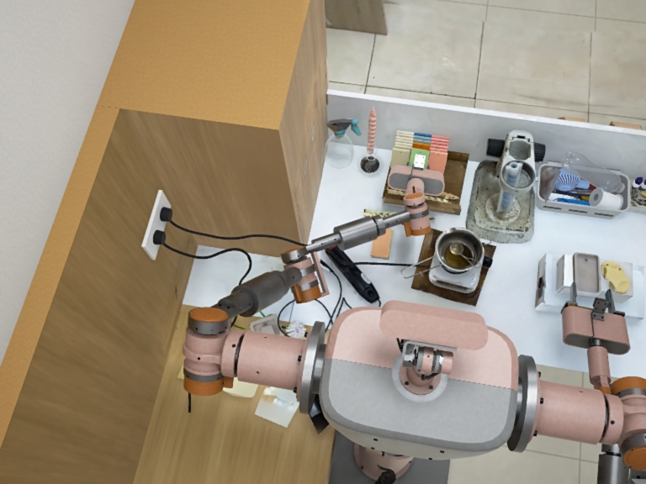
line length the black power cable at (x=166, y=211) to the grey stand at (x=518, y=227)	3.2 feet
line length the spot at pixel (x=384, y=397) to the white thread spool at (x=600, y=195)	3.6 feet
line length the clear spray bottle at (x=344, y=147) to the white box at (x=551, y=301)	2.3 feet
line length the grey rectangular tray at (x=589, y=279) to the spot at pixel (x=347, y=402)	3.0 feet
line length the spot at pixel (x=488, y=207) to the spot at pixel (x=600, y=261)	1.1 feet
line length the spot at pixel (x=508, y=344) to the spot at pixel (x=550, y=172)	3.0 feet
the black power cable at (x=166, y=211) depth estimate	5.1 feet
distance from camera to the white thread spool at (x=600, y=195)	6.0 feet
